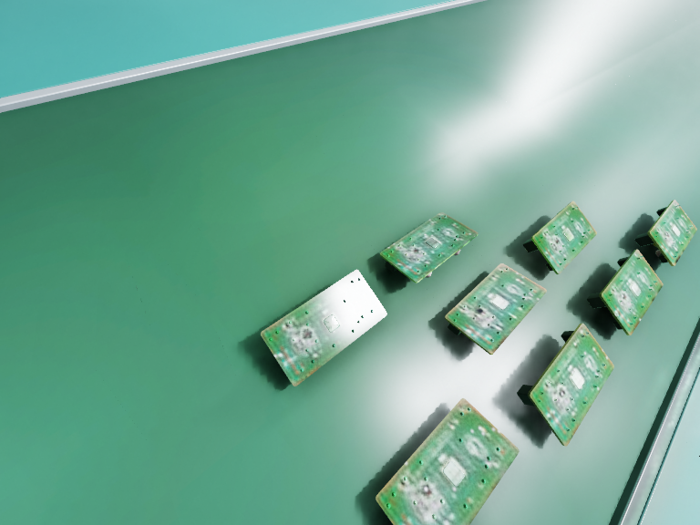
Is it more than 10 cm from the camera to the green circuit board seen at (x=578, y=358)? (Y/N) Y.
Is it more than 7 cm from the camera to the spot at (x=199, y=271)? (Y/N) Y.
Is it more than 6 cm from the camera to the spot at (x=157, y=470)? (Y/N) Y.
